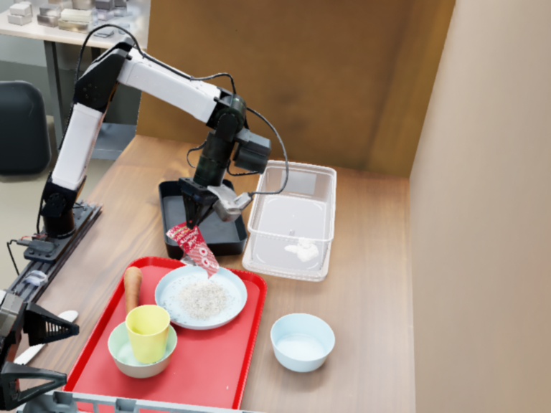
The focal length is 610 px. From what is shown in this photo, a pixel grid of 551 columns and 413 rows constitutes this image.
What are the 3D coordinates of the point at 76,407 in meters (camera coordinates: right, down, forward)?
(-0.304, 0.307, 0.926)

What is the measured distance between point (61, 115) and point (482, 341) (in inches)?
98.55

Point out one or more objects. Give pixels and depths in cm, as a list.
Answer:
- clear plastic bin (306, 218): 151.3 cm
- yellow cup (153, 336): 104.0 cm
- pale blue plate (230, 283): 128.7 cm
- red wrapper (184, 234): 122.7 cm
- light blue bowl (291, 330): 118.2 cm

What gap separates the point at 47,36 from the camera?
251.1 centimetres

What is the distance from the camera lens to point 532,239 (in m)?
0.64

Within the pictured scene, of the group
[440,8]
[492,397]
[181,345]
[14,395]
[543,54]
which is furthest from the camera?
[440,8]

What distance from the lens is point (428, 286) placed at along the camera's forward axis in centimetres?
115.7

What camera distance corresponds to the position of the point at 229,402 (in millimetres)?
1040

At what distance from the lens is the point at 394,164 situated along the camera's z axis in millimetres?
1729

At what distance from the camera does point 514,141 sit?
0.77 m

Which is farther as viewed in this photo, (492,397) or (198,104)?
(198,104)

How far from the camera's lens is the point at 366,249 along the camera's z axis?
1443 millimetres

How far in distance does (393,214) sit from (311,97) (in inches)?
15.38

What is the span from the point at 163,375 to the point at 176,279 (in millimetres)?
253

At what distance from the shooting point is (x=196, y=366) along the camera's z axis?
43.31 inches

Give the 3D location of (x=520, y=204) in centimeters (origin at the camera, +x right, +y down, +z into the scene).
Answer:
(28.2, -0.2, 69.9)

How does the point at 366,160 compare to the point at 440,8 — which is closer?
the point at 440,8

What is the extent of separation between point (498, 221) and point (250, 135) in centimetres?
55.5
